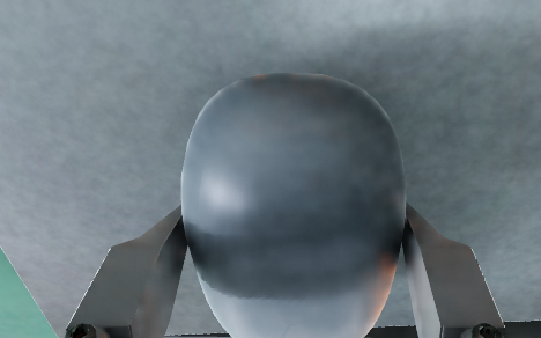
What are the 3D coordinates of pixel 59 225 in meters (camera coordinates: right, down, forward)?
(-0.080, 0.021, 0.209)

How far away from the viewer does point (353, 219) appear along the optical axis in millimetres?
119

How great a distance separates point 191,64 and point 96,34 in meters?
0.028

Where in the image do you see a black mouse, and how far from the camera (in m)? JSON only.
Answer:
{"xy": [280, 229], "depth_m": 0.119}

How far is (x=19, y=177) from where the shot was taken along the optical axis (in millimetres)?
194

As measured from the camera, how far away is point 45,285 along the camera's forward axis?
0.768ft

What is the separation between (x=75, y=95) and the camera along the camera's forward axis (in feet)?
0.555

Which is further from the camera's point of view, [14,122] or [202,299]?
[202,299]

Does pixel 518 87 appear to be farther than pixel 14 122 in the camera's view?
No

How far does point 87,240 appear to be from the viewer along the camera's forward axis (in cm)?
21.4

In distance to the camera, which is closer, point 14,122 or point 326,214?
point 326,214

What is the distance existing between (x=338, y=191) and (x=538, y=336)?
19.3 cm

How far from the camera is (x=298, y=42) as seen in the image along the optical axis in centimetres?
15.1

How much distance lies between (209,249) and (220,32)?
0.204 ft

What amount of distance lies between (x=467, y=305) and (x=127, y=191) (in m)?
0.129

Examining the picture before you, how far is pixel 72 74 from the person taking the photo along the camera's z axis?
0.164m

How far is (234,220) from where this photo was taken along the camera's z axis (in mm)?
120

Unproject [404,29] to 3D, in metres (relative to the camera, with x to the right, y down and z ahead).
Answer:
(0.038, -0.040, 0.145)
